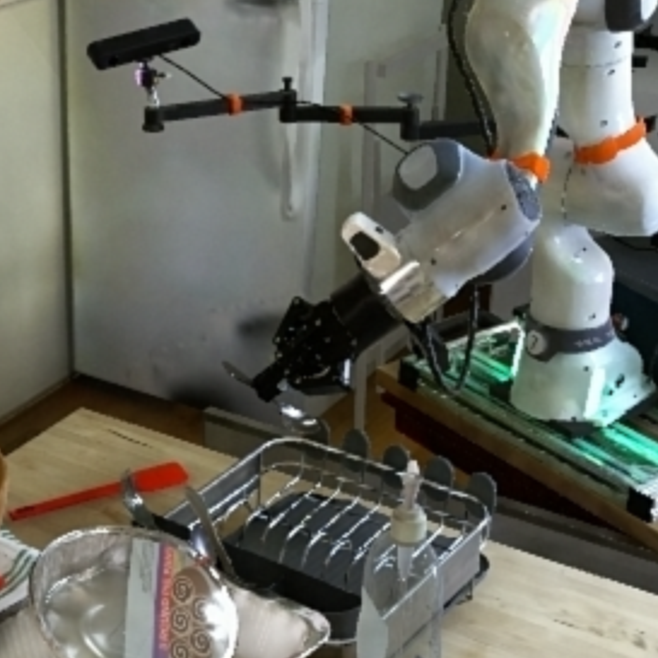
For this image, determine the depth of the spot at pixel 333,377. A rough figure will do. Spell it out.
One hundred sixty-five centimetres.
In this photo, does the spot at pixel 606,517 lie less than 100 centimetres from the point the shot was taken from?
No.
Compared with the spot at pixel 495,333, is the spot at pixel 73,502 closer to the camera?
Yes.
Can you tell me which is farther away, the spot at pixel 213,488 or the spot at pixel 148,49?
The spot at pixel 148,49.
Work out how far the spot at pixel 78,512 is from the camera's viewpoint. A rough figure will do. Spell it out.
Two hundred seven centimetres.
